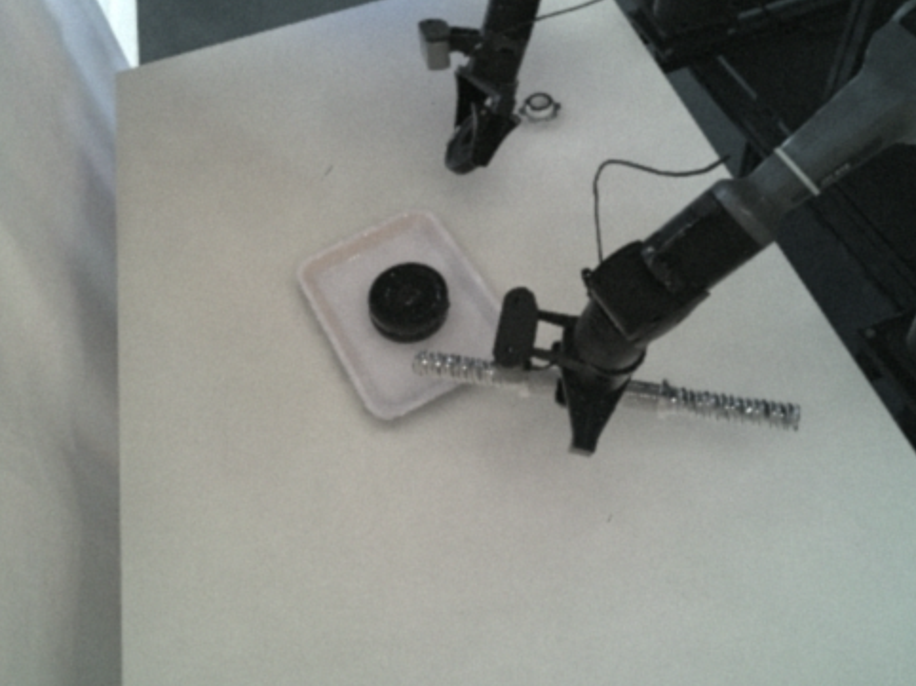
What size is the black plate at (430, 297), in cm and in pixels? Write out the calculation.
Actual size ≈ 9.5 cm
Edge pixels: (368, 308), (448, 288)
Size in pixels = √((448 - 368)² + (308 - 288)²) = 82 px
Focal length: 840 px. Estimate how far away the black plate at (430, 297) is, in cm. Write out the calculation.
Distance from the camera = focal length × actual size / size in pixels = 840 × 9.5 / 82 = 97.3 cm
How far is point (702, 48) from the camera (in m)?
1.180
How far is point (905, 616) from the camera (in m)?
0.733
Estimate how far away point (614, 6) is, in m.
1.288
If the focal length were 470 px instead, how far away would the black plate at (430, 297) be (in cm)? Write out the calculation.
Distance from the camera = focal length × actual size / size in pixels = 470 × 9.5 / 82 = 54.5 cm
